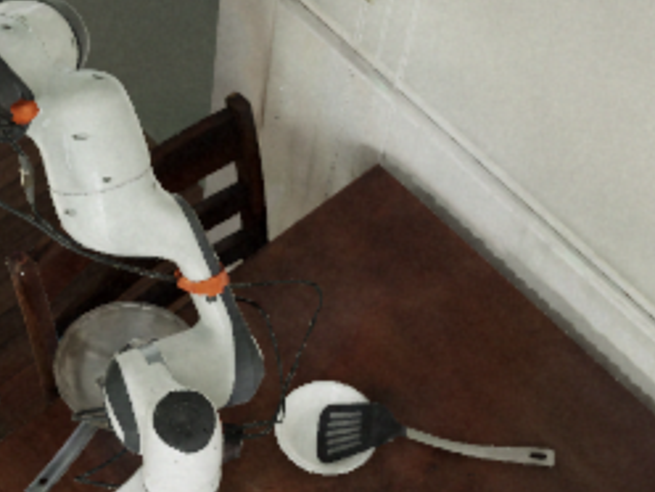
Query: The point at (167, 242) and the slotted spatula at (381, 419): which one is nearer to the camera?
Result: point at (167, 242)
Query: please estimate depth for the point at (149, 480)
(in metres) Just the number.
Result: 1.94
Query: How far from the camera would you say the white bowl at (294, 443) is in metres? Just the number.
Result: 2.31
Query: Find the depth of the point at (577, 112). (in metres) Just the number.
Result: 2.21
